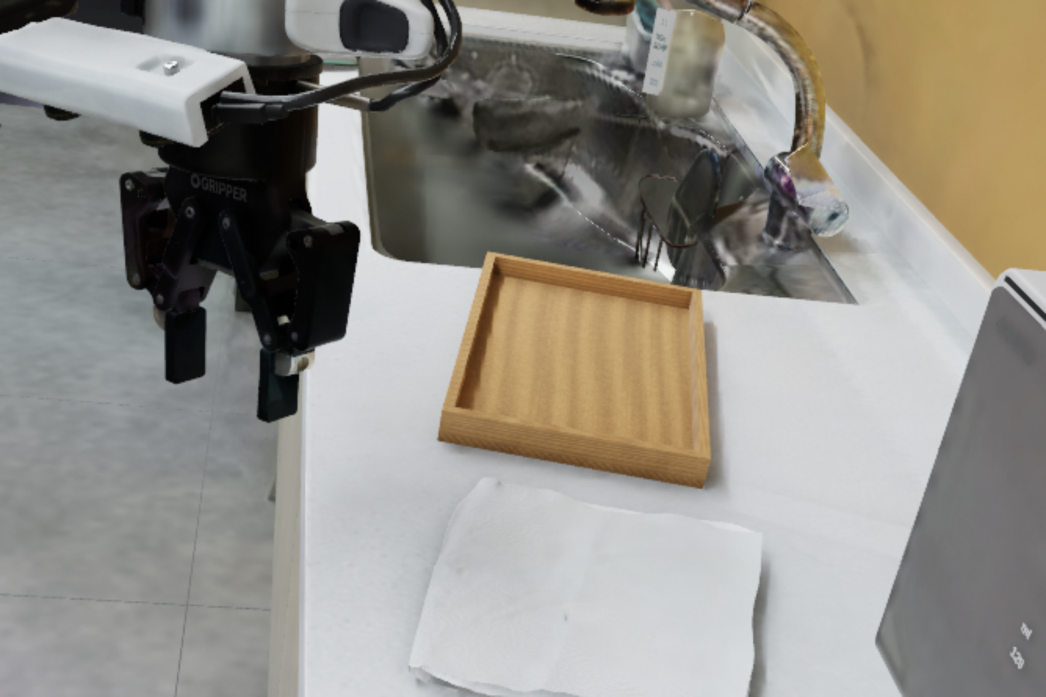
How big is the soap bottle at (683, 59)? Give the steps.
Physical span ≈ 13.2 cm
Edges: (674, 115), (693, 9)
Apparent span = sqrt((693 - 674)^2 + (115 - 9)^2) = 108 px
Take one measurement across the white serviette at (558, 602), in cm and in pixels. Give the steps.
Physical span ≈ 19.3 cm
Edges: (434, 571), (753, 651)
Apparent span = sqrt((753 - 434)^2 + (651 - 571)^2) = 329 px
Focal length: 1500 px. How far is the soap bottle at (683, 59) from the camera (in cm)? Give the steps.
Distance = focal length * physical span / apparent span = 1500 * 13.2 / 108 = 183.3 cm
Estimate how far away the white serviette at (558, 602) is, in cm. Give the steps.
Distance = focal length * physical span / apparent span = 1500 * 19.3 / 329 = 88.0 cm
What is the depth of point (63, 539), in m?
2.337
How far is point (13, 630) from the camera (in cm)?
212.9
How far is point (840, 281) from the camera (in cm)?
145.4
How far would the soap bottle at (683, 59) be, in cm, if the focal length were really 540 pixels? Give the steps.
Distance = focal length * physical span / apparent span = 540 * 13.2 / 108 = 66.0 cm
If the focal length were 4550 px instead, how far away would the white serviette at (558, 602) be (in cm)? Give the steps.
Distance = focal length * physical span / apparent span = 4550 * 19.3 / 329 = 266.9 cm
